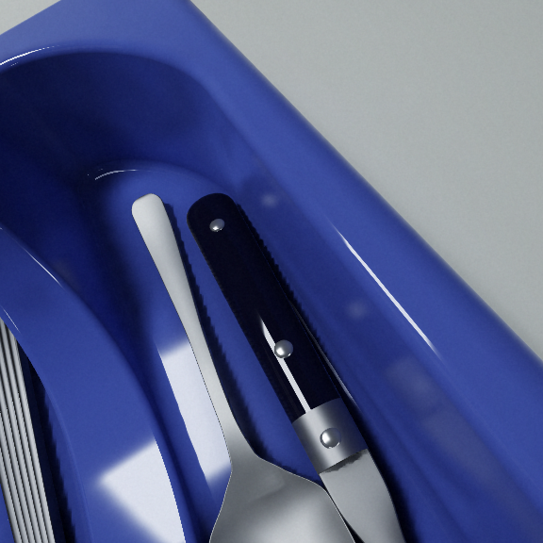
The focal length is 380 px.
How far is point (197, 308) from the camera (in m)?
0.104
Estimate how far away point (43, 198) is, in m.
0.109
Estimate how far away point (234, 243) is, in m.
0.102
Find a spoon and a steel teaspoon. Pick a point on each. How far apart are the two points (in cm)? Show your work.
Spoon: at (308, 387), depth ≈ 8.0 cm
Steel teaspoon: at (254, 481), depth ≈ 8.1 cm
Gap in the image plane ≈ 2.3 cm
Depth gap = 8.1 - 8.0 = 0.1 cm
Distance = √(gap in the image plane² + depth gap²) = √(2.3² + 0.1²) = 2.3 cm
